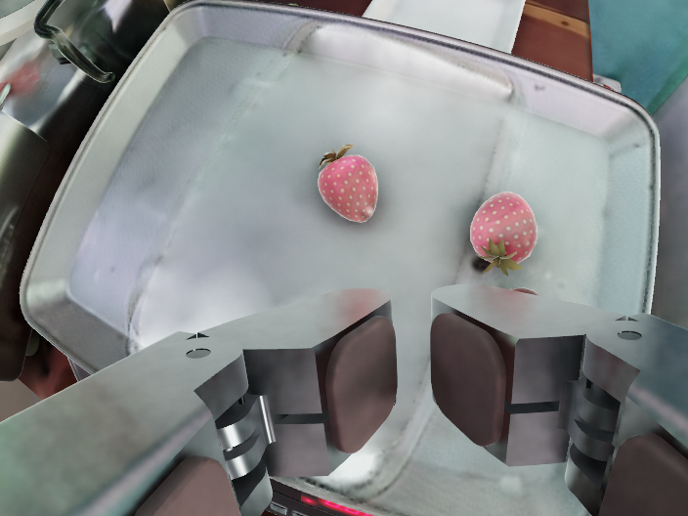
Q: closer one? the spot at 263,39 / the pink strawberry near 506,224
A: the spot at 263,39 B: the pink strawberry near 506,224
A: B
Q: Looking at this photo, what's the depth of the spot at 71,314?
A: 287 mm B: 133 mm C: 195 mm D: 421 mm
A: C
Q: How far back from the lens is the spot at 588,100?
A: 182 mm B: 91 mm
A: A
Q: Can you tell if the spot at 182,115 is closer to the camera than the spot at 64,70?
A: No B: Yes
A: B
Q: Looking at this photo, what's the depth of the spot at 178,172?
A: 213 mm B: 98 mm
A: A
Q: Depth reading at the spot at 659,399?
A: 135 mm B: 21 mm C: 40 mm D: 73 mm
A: C
